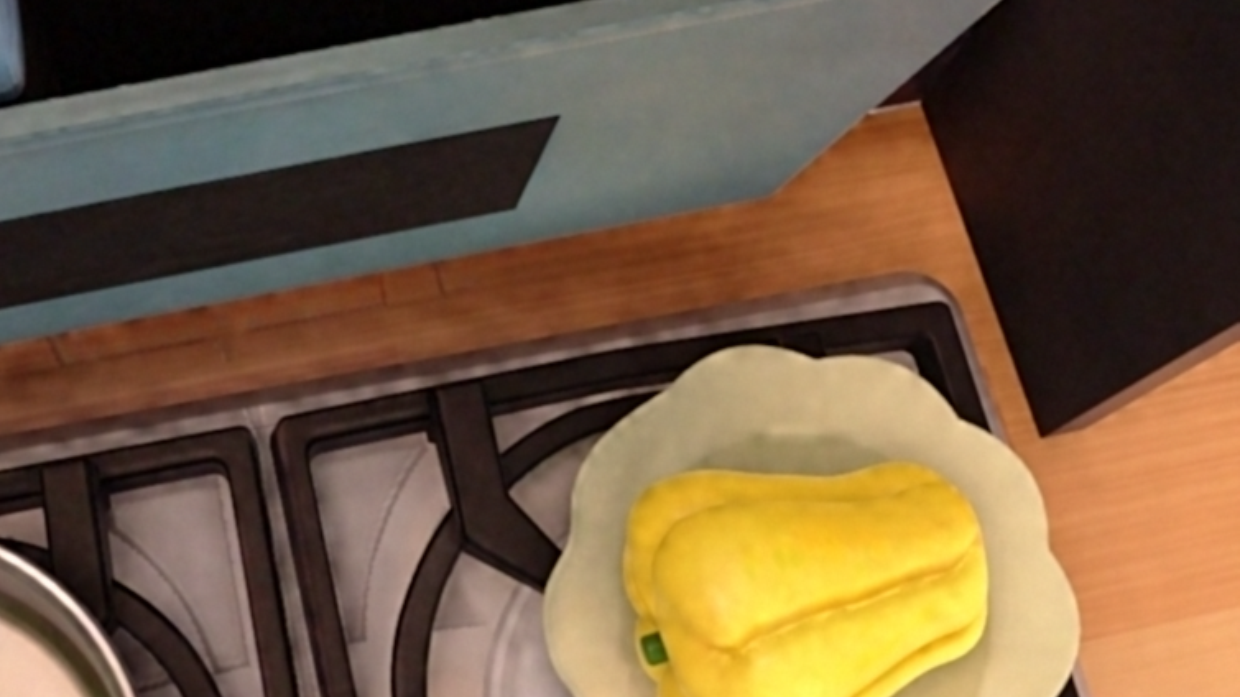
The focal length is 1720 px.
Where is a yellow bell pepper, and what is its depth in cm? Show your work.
Location: (742, 554)
Edges: (635, 635), (984, 620)
Size in the image = sqrt((984 - 635)^2 + (635 - 620)^2) = 349 px
True size: about 5.7 cm
Distance = focal length * true size / size in the image = 1720 * 5.7 / 349 = 28.1 cm
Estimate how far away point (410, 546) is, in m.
0.332
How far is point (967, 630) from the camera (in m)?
0.281
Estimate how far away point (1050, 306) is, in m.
0.343
